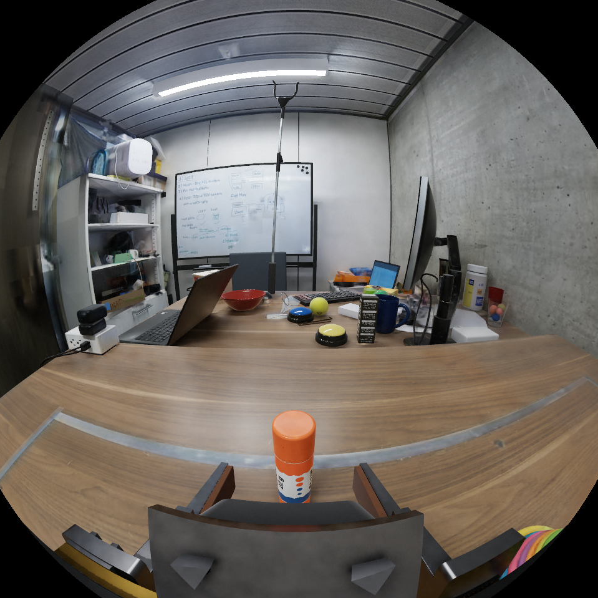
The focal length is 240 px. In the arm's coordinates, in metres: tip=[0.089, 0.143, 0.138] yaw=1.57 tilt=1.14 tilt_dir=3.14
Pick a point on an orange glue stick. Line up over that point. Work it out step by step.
Orange glue stick: at (290, 484)
Where the gripper would land: (294, 535)
Error right in the image ≈ -0.003 m
Error up in the image ≈ 0.025 m
Image right, in the arm's axes = (cos(yaw), sin(yaw)) = (cos(1.57), sin(1.57)) = (0.001, 1.000)
Image up, in the arm's axes = (-sin(yaw), cos(yaw)) = (-1.000, 0.001)
Move = error right * image right + error up * image up = -0.003 * (0.001, 1.000) + 0.025 * (-1.000, 0.001) = (-0.025, -0.003) m
Goal = tip + move = (0.089, 0.143) + (-0.025, -0.003) = (0.064, 0.140) m
Length of the move = sqrt((-0.025)^2 + (-0.003)^2) = 0.025 m
Lined up to begin with (within 0.02 m)? 0.025 >= 0.02, so no
